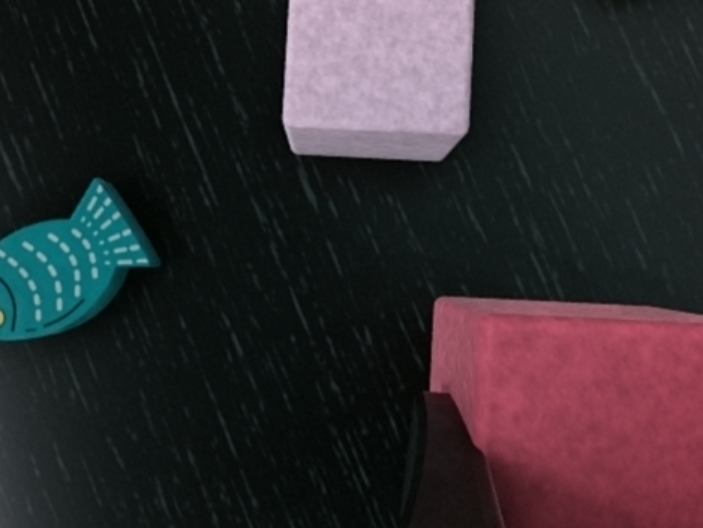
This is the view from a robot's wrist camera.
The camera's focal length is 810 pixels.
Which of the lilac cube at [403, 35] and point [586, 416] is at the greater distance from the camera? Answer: the lilac cube at [403, 35]
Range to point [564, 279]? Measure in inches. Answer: 7.1 inches
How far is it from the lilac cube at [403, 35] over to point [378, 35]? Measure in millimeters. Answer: 5 millimeters
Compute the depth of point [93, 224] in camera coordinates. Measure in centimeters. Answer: 16.7 centimeters
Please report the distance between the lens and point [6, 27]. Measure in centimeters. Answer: 17.9 centimeters
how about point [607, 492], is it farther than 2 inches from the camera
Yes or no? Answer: yes
